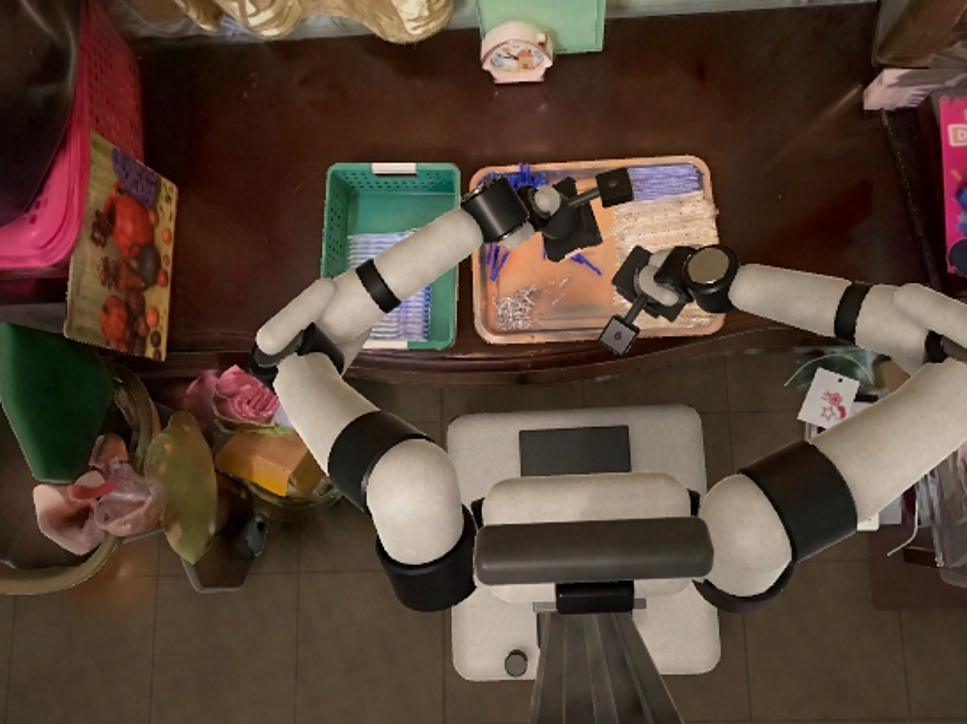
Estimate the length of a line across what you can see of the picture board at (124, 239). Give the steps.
Actual size ~ 30.5 cm
Edge pixels: (113, 350), (133, 157)
Size in the image = sqrt((133 - 113)**2 + (350 - 157)**2) = 194 px
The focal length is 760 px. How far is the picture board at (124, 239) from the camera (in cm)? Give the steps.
Depth = focal length * actual size / size in the image = 760 * 30.5 / 194 = 119.5 cm
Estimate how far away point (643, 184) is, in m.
1.235
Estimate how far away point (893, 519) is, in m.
1.494
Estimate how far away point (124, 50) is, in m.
1.286
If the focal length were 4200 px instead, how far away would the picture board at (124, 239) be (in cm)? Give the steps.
Depth = focal length * actual size / size in the image = 4200 * 30.5 / 194 = 660.3 cm
